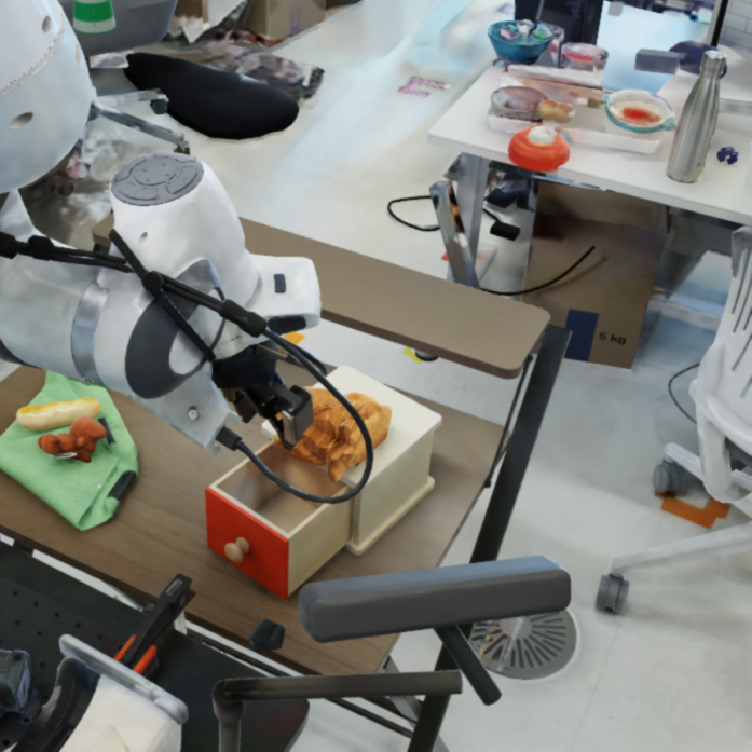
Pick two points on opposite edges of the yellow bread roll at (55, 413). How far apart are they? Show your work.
Actual span ~ 10.0 cm
Endpoints: (17, 420), (100, 407)
Apparent span = sqrt((100 - 17)**2 + (420 - 407)**2) = 84 px
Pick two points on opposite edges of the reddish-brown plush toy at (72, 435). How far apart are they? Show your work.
Actual span ~ 5.9 cm
Endpoints: (59, 458), (85, 415)
Apparent span = sqrt((85 - 59)**2 + (458 - 415)**2) = 50 px
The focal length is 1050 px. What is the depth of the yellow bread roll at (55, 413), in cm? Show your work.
Depth = focal length * actual span / apparent span = 1050 * 10.0 / 84 = 125.0 cm
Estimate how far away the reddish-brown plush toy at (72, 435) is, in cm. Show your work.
Depth = focal length * actual span / apparent span = 1050 * 5.9 / 50 = 123.9 cm
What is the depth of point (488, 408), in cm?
245.8
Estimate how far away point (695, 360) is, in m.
2.631
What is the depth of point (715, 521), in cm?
219.5
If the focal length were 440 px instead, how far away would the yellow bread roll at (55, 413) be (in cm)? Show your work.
Depth = focal length * actual span / apparent span = 440 * 10.0 / 84 = 52.4 cm
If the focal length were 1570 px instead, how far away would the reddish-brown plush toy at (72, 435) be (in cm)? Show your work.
Depth = focal length * actual span / apparent span = 1570 * 5.9 / 50 = 185.3 cm
